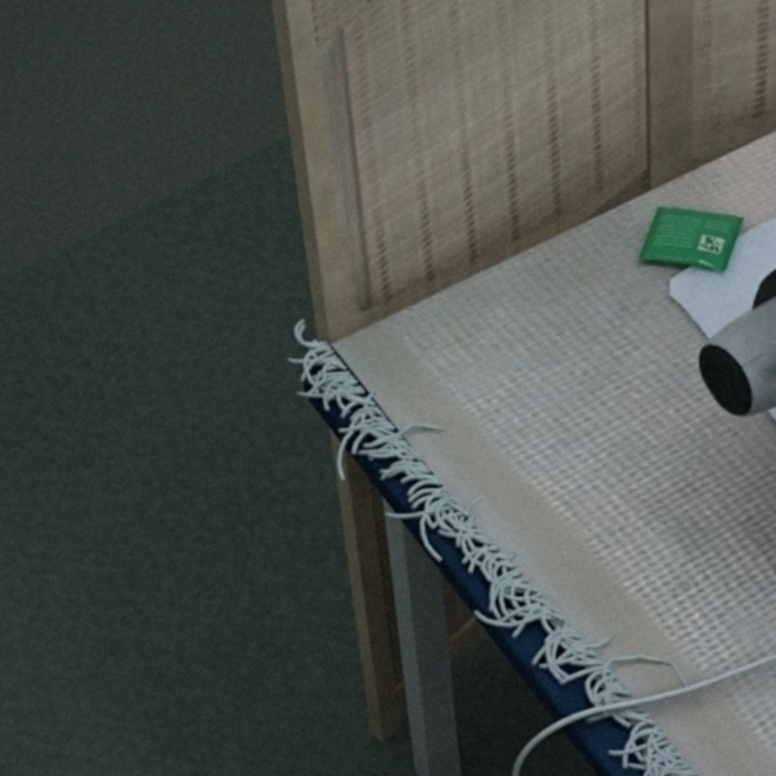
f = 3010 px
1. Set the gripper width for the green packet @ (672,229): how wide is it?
~0.09 meters.
